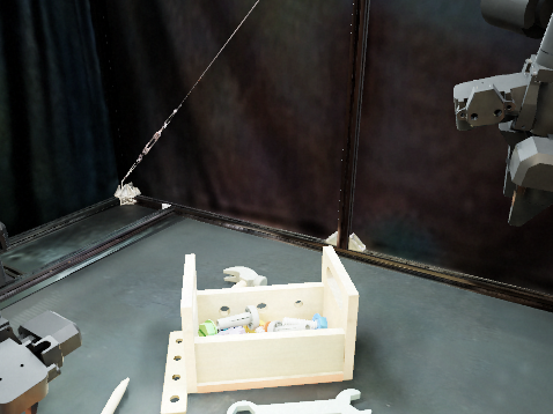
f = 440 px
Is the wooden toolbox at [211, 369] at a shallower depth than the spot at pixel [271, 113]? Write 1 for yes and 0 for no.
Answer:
1
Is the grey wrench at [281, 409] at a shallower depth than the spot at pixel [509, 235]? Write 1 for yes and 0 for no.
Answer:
1
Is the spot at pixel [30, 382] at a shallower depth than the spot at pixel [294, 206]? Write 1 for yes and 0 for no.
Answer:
1
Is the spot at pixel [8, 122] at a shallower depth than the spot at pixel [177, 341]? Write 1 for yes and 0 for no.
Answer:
0
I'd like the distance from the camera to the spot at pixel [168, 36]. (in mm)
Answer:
around 922 mm
